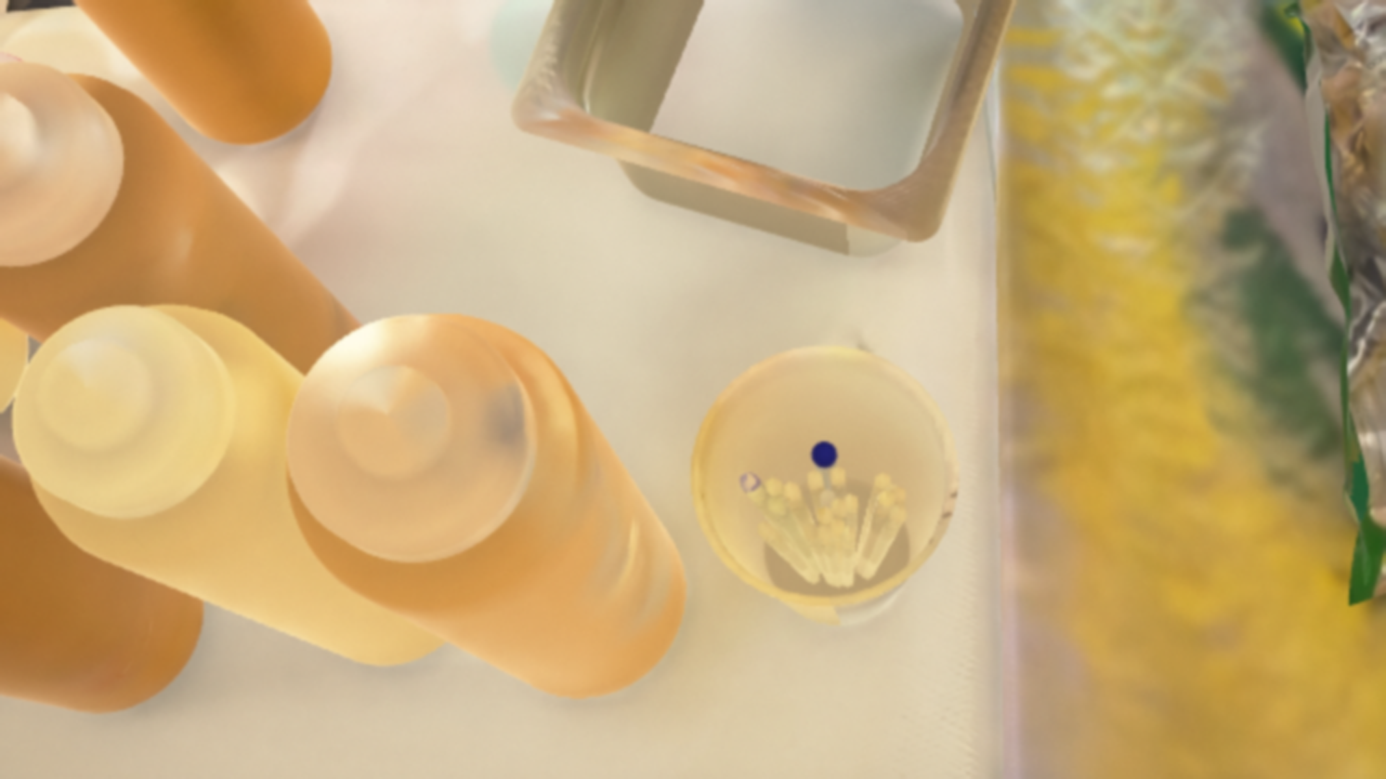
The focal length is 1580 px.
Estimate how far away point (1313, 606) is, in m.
0.629
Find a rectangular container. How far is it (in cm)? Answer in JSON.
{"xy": [579, 55], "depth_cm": 65.6}
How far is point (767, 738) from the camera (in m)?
0.650
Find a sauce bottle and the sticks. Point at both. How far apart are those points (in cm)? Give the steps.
Sauce bottle: pixel (579, 624), depth ~ 52.2 cm
Sticks: pixel (839, 535), depth ~ 52.6 cm
Gap across the image ~ 9.1 cm
Depth gap = 52.6 - 52.2 = 0.4 cm
Total distance = sqrt(gap across the image**2 + depth gap**2) = sqrt(9.1**2 + 0.4**2) = 9.1 cm
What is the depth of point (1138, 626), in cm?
63.5
